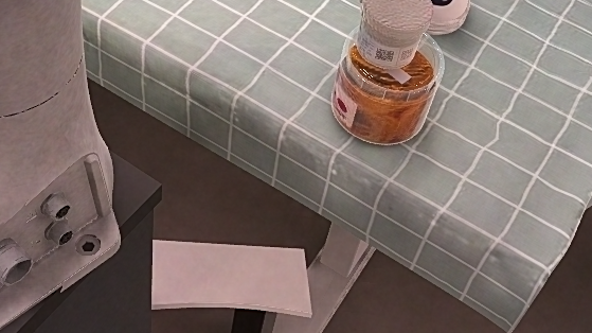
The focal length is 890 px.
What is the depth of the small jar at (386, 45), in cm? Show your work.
Actual size ≈ 4.6 cm
Endpoints: (356, 37), (414, 54)
Size in pixels = √((414 − 356)² + (54 − 37)²) = 60 px
Distance from the camera = focal length × actual size / size in pixels = 890 × 4.6 / 60 = 68.2 cm
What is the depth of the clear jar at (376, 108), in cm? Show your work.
Actual size ≈ 7.9 cm
Endpoints: (331, 94), (423, 123)
Size in pixels = √((423 − 331)² + (123 − 94)²) = 96 px
Distance from the camera = focal length × actual size / size in pixels = 890 × 7.9 / 96 = 73.2 cm
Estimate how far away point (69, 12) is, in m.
0.484
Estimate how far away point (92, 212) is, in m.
0.610
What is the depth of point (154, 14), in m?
0.780
